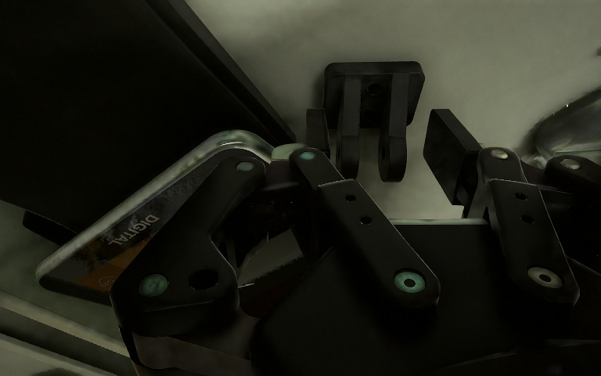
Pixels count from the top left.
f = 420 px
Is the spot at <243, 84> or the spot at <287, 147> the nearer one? the spot at <287, 147>
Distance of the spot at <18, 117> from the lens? about 15.4 cm
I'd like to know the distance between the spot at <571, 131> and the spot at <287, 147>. about 13.2 cm
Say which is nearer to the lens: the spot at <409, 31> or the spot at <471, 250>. the spot at <471, 250>
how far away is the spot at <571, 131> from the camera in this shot about 18.4 cm
